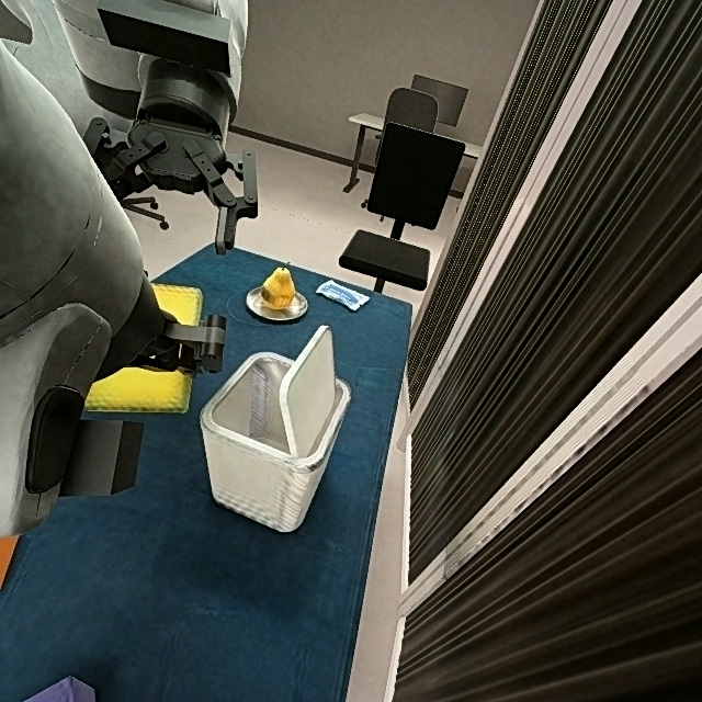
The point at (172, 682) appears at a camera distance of 13 inches.
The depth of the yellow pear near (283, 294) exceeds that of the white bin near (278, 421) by 9 inches.
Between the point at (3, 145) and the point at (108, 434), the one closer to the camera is the point at (3, 145).
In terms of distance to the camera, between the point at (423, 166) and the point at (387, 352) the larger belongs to the point at (423, 166).
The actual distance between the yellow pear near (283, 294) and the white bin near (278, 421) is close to 13 inches.
